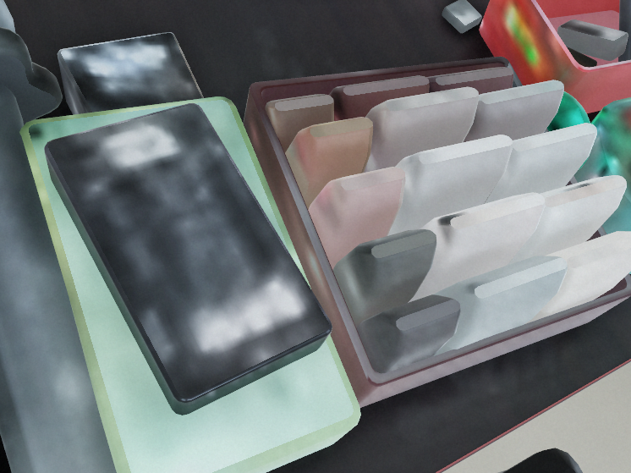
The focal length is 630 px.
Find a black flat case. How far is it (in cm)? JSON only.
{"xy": [187, 297], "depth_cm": 20.8}
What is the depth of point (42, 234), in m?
0.225
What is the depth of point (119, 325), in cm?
21.6
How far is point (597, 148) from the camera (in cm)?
33.3
